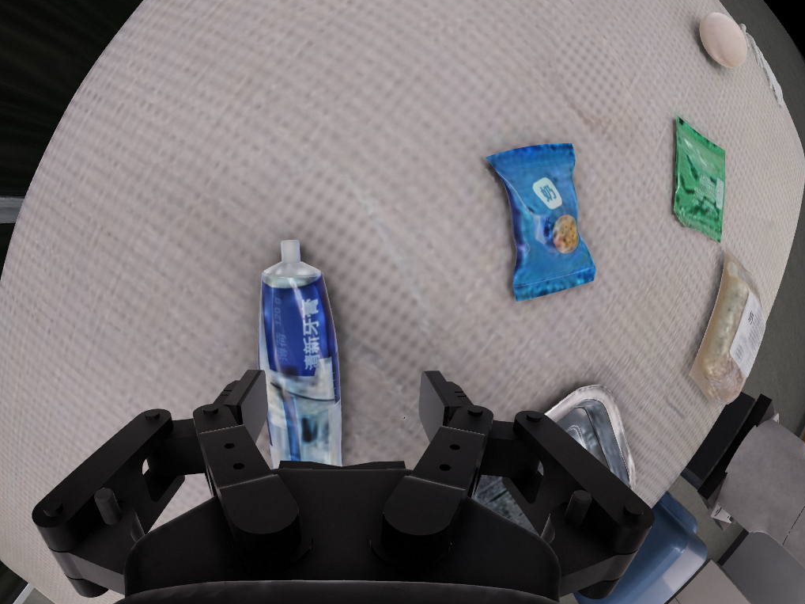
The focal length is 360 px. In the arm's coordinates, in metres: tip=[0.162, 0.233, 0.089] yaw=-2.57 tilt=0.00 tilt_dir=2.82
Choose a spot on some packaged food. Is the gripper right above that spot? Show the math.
Packaged food: at (723, 355)
Where the gripper would land: (344, 337)
Gap right in the image ≈ 0.349 m
Gap up in the image ≈ -0.009 m
Image right, in the arm's axes = (cos(yaw), sin(yaw)) = (cos(-2.57), sin(-2.57)) = (-0.841, -0.541)
Image up, in the arm's axes = (-sin(yaw), cos(yaw)) = (0.541, -0.841)
Move = gap right × image right + gap up × image up = 0.349 × (-0.841, -0.541) + (-0.009) × (0.541, -0.841) = (-0.298, -0.181) m
New position = tip + move = (0.162, 0.233) + (-0.298, -0.181) = (-0.136, 0.052) m
Distance to move = √((-0.298)² + (-0.181)²) = 0.349 m
Lined up (within 0.02 m)? 0.349 ≥ 0.02, so no
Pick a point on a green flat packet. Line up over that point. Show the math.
Green flat packet: at (692, 192)
Where the gripper would land: (344, 337)
Gap right in the image ≈ 0.298 m
Gap up in the image ≈ 0.131 m
Image right, in the arm's axes = (cos(yaw), sin(yaw)) = (cos(-2.57), sin(-2.57)) = (-0.841, -0.541)
Image up, in the arm's axes = (-sin(yaw), cos(yaw)) = (0.541, -0.841)
Move = gap right × image right + gap up × image up = 0.298 × (-0.841, -0.541) + 0.131 × (0.541, -0.841) = (-0.180, -0.271) m
New position = tip + move = (0.162, 0.233) + (-0.180, -0.271) = (-0.018, -0.038) m
Distance to move = √((-0.180)² + (-0.271)²) = 0.325 m
Lined up before moving (within 0.02 m)? 0.325 ≥ 0.02, so no
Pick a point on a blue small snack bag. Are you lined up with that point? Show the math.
Blue small snack bag: at (528, 181)
Where the gripper would land: (344, 337)
Gap right in the image ≈ 0.115 m
Gap up in the image ≈ 0.105 m
Image right, in the arm's axes = (cos(yaw), sin(yaw)) = (cos(-2.57), sin(-2.57)) = (-0.841, -0.541)
Image up, in the arm's axes = (-sin(yaw), cos(yaw)) = (0.541, -0.841)
Move = gap right × image right + gap up × image up = 0.115 × (-0.841, -0.541) + 0.105 × (0.541, -0.841) = (-0.040, -0.151) m
New position = tip + move = (0.162, 0.233) + (-0.040, -0.151) = (0.122, 0.082) m
Distance to move = √((-0.040)² + (-0.151)²) = 0.156 m
Lined up (within 0.02 m)? 0.156 ≥ 0.02, so no
